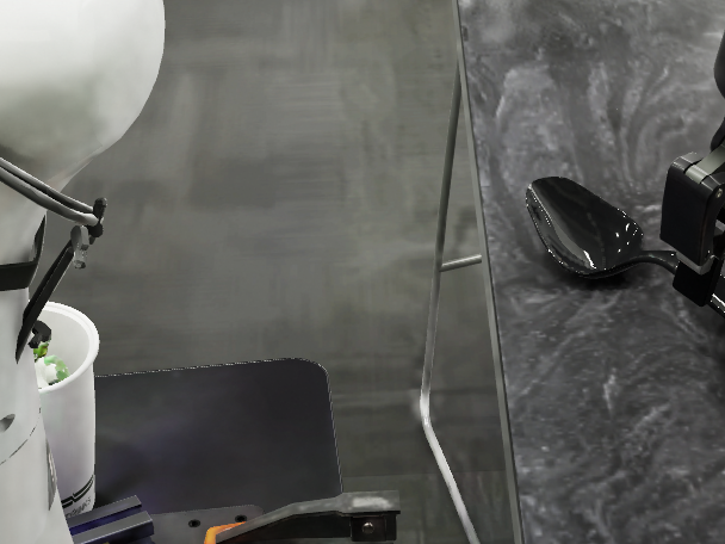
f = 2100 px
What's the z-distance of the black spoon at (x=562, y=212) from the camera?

Approx. 120.8 cm.

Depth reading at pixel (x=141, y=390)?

Approx. 125.9 cm.

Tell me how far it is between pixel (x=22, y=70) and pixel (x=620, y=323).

Approx. 47.8 cm.

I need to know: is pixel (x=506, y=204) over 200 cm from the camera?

No.

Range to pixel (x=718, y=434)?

Approx. 106.1 cm.

